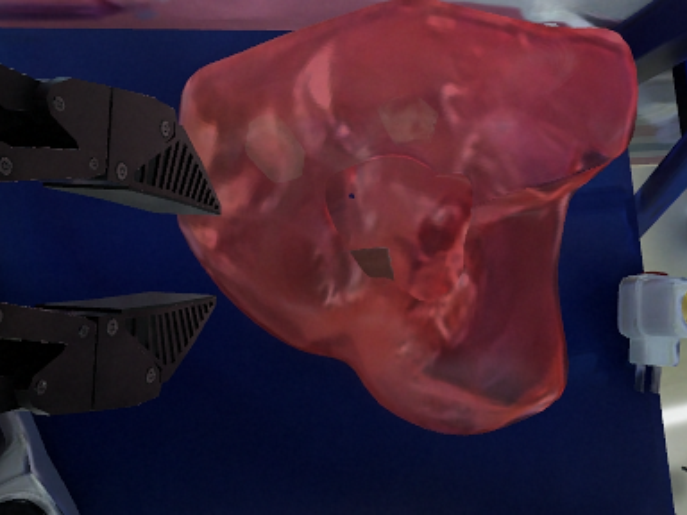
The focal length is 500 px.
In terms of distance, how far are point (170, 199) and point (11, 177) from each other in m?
0.065

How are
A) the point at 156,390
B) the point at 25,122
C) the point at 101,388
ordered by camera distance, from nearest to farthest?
the point at 25,122
the point at 101,388
the point at 156,390

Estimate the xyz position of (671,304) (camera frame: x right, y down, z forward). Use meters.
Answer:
(0.194, 0.028, 0.279)

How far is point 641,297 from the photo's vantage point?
300 millimetres

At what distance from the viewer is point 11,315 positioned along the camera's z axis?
10.2cm

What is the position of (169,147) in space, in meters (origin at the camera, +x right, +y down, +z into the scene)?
(-0.055, -0.035, 0.164)

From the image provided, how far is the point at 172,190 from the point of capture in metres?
0.168

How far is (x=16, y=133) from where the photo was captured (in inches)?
4.58

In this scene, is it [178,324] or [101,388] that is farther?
[178,324]

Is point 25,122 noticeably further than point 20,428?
No

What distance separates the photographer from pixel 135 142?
0.144 m

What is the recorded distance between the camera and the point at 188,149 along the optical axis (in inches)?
6.90

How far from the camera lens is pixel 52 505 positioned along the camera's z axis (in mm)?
234

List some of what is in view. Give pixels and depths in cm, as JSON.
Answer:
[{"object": "white plug", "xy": [643, 315], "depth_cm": 29.7}, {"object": "red plastic bag", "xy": [478, 204], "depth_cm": 26.1}]

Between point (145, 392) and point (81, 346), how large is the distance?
0.121 feet

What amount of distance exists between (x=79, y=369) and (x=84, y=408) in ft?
0.035

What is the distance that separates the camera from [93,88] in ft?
0.410

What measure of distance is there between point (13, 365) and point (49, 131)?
2.03 inches
